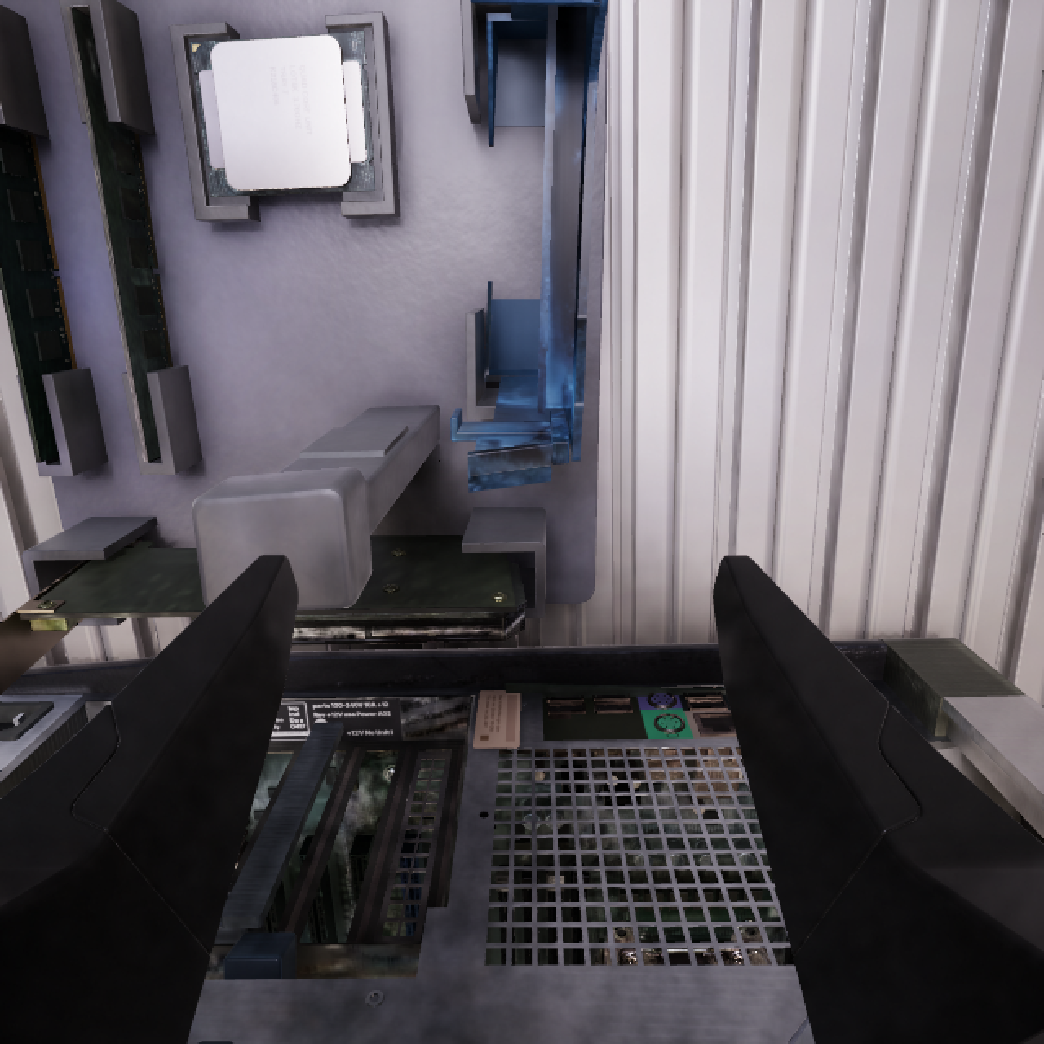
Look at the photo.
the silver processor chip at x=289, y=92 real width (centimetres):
5.4
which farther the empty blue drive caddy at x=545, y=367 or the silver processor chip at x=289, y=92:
silver processor chip
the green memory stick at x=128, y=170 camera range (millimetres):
241
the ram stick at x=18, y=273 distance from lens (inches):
9.6
